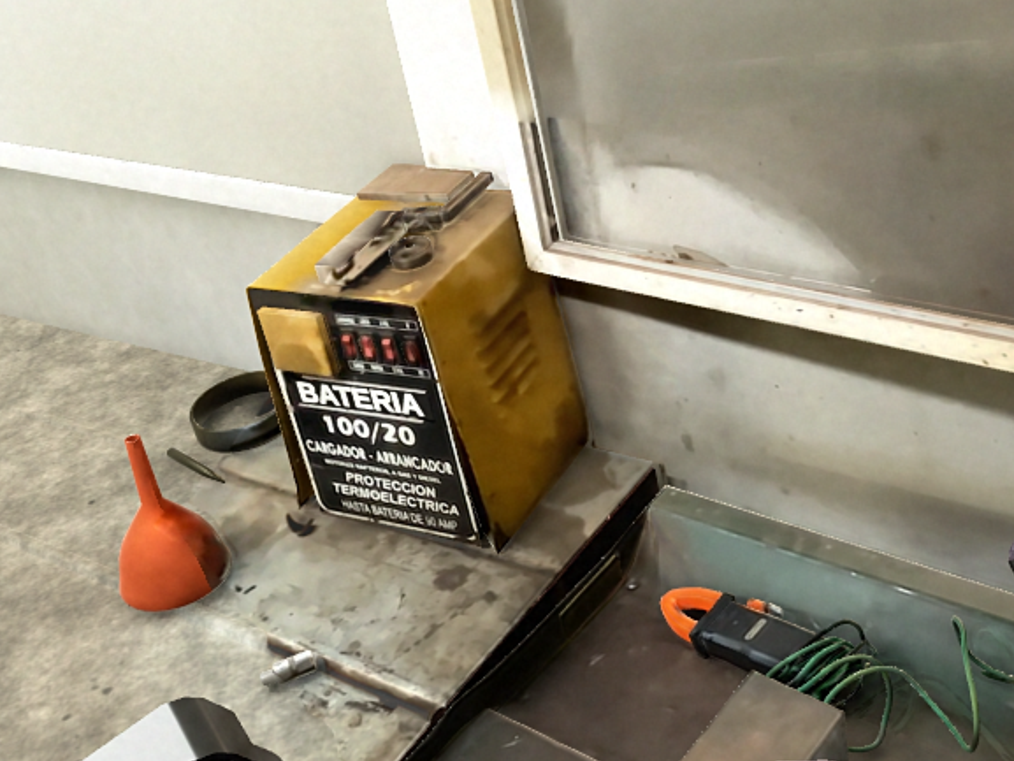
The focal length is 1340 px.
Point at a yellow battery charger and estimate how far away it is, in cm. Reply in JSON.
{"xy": [405, 385], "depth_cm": 120.5}
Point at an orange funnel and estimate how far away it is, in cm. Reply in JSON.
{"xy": [173, 549], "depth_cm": 127.5}
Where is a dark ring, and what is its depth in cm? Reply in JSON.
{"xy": [252, 440], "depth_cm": 150.5}
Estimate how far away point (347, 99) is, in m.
1.403
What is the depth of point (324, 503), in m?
1.359
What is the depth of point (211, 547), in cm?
130.0
